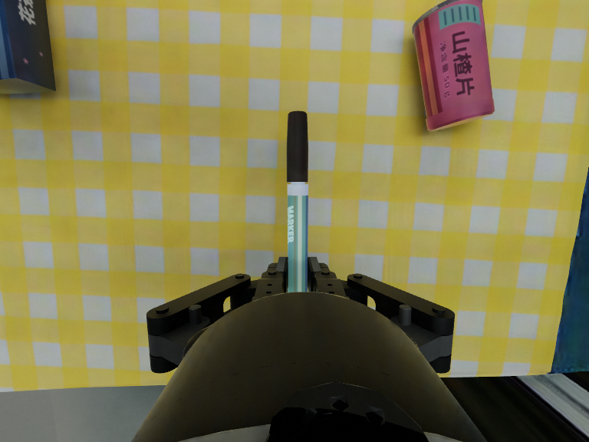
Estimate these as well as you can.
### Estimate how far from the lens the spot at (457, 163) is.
Close to 264 mm.

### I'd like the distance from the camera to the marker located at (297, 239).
Somewhere near 193 mm.

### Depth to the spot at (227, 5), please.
I'd estimate 245 mm.

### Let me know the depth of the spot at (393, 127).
Maybe 259 mm.

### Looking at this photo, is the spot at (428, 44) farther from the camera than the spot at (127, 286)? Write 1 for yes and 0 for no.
0

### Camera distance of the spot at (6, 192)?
I'd estimate 266 mm.

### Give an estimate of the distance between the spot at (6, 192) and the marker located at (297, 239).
I get 296 mm.

